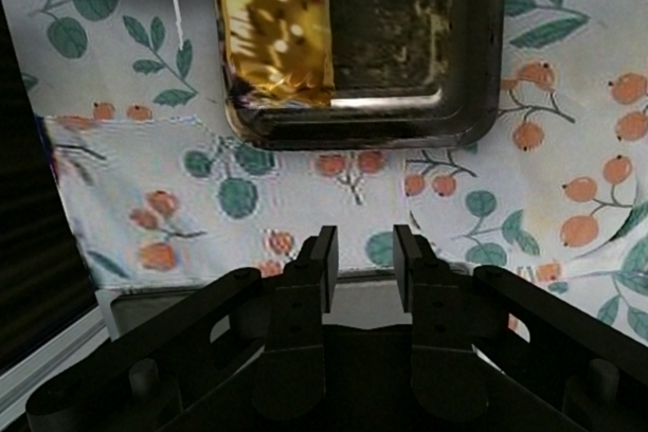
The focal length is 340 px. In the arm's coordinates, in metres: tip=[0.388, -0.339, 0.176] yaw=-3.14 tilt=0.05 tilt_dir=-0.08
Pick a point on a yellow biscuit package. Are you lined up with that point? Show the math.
Yellow biscuit package: pixel (276, 14)
Where the gripper would land: (371, 188)
Gap right in the picture ≈ -0.049 m
Gap up in the picture ≈ 0.113 m
Picture right, in the arm's axes = (cos(yaw), sin(yaw)) = (cos(-3.14), sin(-3.14)) = (-1.000, -0.002)
Picture up, in the arm's axes = (-sin(yaw), cos(yaw)) = (0.002, -1.000)
Move = gap right * picture right + gap up * picture up = -0.049 * (-1.000, -0.002) + 0.113 * (0.002, -1.000) = (0.049, -0.113) m
New position = tip + move = (0.388, -0.339) + (0.049, -0.113) = (0.437, -0.452) m
Distance to move = sqrt(0.049^2 + (-0.113)^2) = 0.123 m
Lined up (within 0.02 m)? 0.123 >= 0.02, so no
